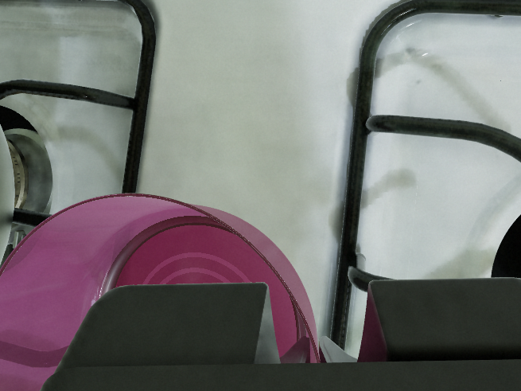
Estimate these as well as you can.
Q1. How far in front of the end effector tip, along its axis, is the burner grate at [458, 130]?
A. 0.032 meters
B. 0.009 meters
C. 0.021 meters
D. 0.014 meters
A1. A

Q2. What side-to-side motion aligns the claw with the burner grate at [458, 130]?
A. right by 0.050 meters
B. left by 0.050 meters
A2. A

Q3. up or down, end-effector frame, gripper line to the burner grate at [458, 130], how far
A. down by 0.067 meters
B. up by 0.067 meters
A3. B

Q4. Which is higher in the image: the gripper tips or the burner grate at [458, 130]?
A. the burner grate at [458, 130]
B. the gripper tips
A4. A

